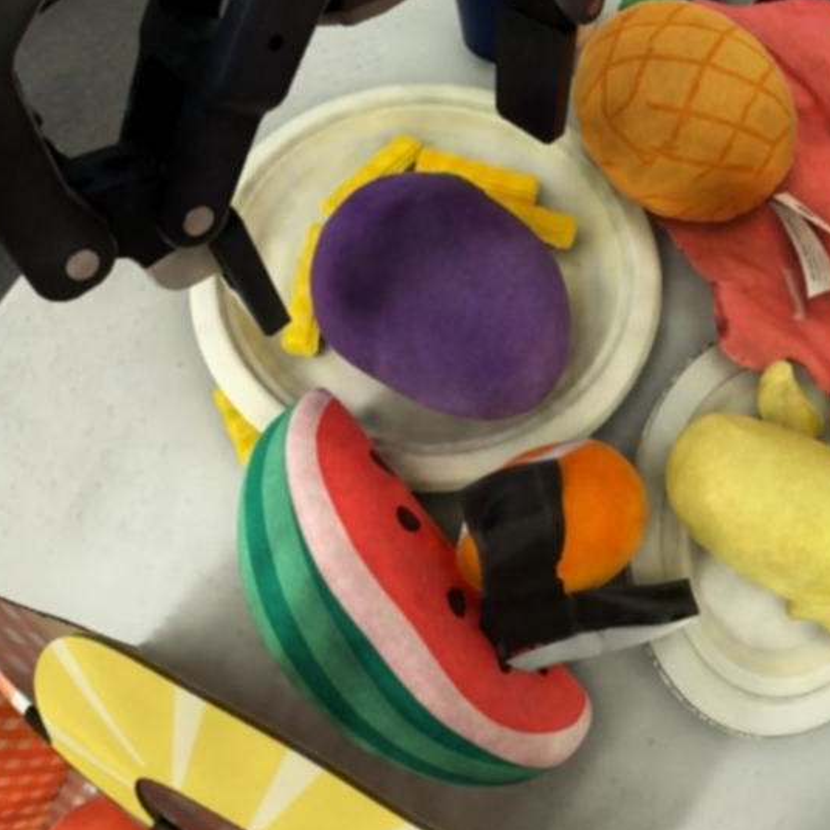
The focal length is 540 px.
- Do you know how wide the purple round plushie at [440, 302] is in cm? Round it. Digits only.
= 8
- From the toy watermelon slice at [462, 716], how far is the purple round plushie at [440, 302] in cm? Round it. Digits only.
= 10
